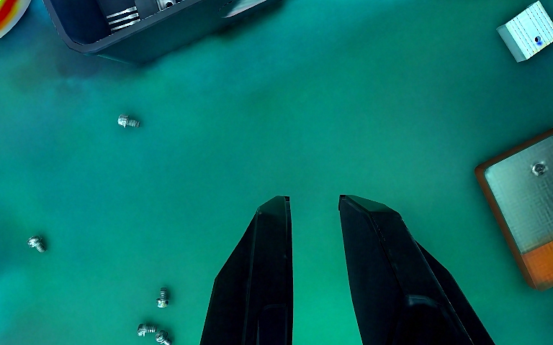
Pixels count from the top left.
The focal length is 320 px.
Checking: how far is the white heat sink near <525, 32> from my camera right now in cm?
12.8 cm
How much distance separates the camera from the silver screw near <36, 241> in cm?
14.8 cm
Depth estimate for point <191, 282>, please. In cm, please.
15.3 cm
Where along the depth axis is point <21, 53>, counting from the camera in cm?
14.1 cm
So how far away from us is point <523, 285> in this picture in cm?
14.8 cm
